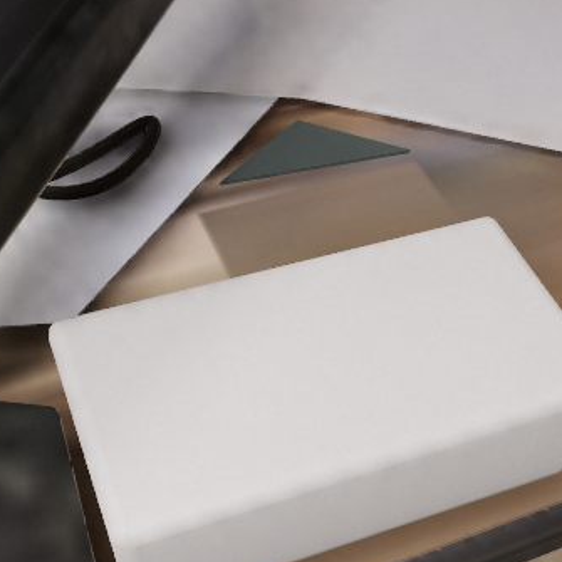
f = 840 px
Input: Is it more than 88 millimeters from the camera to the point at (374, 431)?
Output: Yes.
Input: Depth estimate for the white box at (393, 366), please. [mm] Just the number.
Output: 223
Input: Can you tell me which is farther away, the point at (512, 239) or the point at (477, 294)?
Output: point at (512, 239)
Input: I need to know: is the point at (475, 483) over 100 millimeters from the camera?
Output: Yes.
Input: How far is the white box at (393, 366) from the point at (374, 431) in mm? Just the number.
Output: 22
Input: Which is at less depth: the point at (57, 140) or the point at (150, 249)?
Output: point at (57, 140)
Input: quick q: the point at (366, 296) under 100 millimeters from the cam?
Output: No.
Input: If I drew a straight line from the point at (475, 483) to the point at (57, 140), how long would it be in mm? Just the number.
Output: 147
